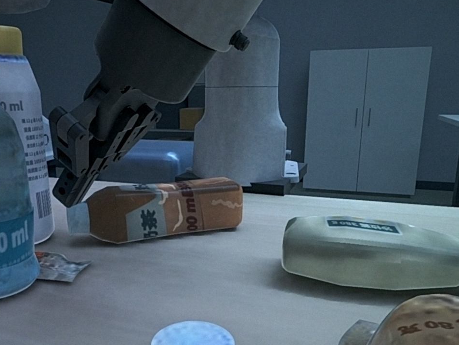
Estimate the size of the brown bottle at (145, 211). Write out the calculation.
True size ≈ 15.9 cm
Edges: (89, 217), (242, 203)
Apparent size = √((242 − 89)² + (217 − 203)²) = 154 px
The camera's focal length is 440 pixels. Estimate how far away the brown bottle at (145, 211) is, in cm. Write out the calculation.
Depth = focal length × true size / apparent size = 440 × 15.9 / 154 = 45.4 cm
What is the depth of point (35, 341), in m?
0.27
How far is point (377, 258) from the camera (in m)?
0.31
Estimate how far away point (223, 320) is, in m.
0.29
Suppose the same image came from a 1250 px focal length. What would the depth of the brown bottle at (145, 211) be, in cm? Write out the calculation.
Depth = focal length × true size / apparent size = 1250 × 15.9 / 154 = 129.1 cm
